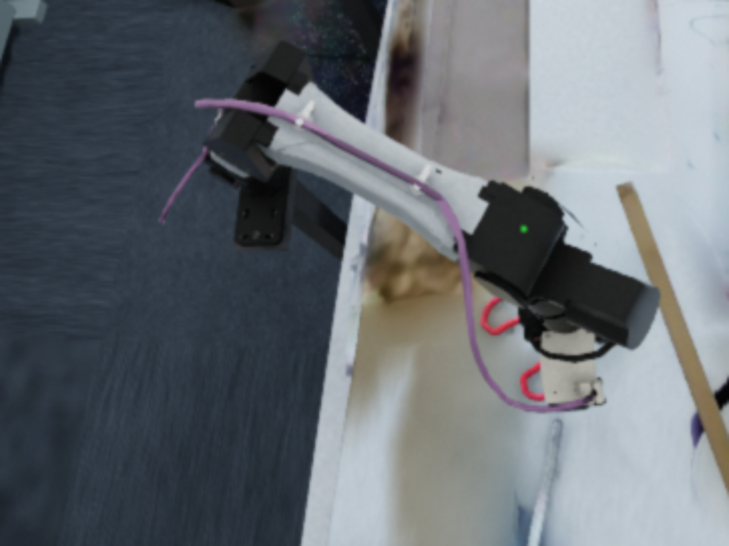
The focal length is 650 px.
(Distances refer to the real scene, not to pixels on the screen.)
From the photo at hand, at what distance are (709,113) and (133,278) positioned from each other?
1.630m

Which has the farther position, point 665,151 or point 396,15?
point 396,15

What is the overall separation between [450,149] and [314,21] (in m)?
1.300

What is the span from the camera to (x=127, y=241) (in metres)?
2.018

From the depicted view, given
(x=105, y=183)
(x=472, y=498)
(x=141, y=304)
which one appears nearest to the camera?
(x=472, y=498)

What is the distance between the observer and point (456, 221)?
1.589ft

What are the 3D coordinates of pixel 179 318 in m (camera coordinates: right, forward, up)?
(-0.500, 1.892, -0.123)

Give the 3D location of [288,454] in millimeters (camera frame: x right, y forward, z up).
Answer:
(-183, 1685, -454)

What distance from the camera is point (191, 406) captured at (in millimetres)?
1808

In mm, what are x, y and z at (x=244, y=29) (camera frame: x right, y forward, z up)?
(-367, 2095, 764)

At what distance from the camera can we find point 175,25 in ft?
7.180

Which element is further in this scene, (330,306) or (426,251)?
(330,306)

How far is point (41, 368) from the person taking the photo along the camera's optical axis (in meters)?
1.996

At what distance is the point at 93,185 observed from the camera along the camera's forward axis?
2.116 m

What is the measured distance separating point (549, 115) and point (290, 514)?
1200 millimetres

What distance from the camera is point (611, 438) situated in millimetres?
733

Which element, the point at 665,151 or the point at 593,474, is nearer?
the point at 593,474

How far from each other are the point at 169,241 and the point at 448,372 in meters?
1.345

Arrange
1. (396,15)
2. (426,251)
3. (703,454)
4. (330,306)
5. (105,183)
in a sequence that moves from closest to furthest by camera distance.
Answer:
1. (703,454)
2. (426,251)
3. (396,15)
4. (330,306)
5. (105,183)

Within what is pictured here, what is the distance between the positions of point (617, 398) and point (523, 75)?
0.456 meters

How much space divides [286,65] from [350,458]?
508 millimetres

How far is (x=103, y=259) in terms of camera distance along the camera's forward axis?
2028 millimetres

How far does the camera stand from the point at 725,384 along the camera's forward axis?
706mm
